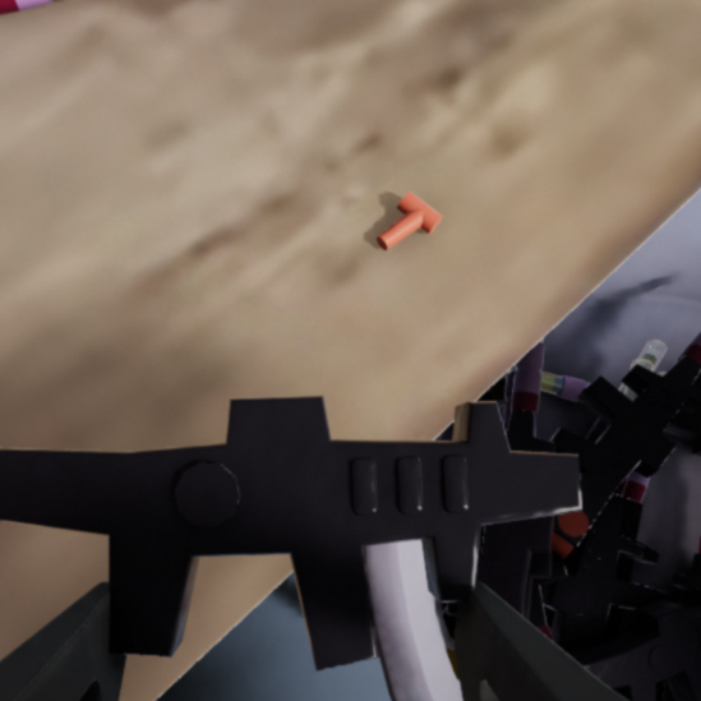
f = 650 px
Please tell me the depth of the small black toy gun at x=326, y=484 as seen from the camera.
Roughly 99 millimeters
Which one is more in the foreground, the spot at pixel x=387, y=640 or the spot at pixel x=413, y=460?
The spot at pixel x=413, y=460
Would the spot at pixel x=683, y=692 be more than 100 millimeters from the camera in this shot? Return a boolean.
True
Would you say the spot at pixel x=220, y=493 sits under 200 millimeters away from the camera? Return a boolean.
True
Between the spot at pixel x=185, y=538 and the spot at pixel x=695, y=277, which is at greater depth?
The spot at pixel x=695, y=277
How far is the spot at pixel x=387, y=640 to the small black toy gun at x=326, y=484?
Roughly 98 millimeters
